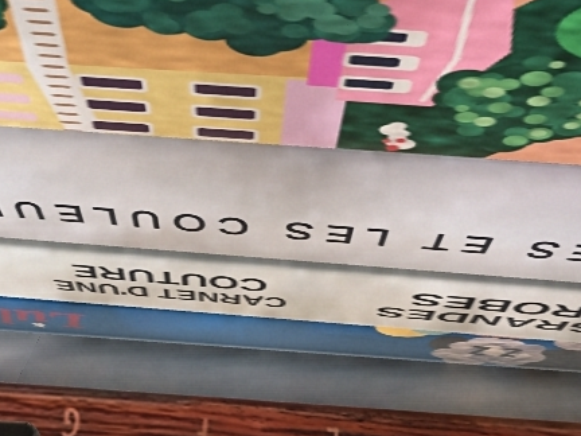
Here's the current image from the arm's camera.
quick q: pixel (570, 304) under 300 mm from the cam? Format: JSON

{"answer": true}

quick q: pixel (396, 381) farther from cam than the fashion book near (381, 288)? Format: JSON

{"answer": true}

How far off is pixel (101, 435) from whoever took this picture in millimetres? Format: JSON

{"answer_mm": 237}

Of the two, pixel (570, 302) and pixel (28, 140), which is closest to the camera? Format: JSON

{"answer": "pixel (28, 140)"}

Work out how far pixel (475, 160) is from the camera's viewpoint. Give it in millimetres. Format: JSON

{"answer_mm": 178}

